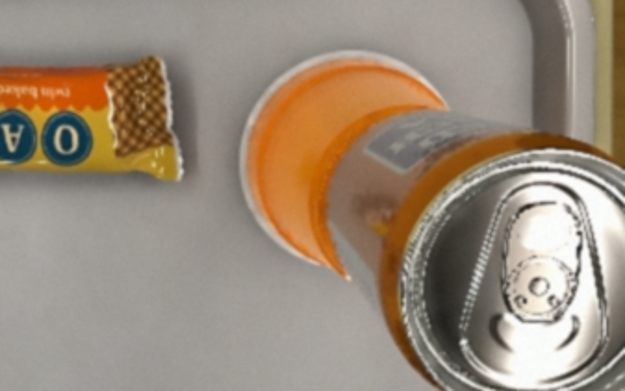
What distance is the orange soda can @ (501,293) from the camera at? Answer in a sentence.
It's 19.2cm away.
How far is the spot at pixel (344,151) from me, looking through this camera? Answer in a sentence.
The camera is 28.8cm from the spot at pixel (344,151).
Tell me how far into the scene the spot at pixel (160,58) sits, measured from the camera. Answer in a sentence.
It's about 39.7cm away.
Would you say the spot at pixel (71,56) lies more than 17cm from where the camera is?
yes
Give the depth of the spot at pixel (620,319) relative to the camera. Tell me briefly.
Close to 19.6cm.
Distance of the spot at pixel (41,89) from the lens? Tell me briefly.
Looks like 36.7cm.
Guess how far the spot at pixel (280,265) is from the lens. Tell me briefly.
Maybe 41.5cm.
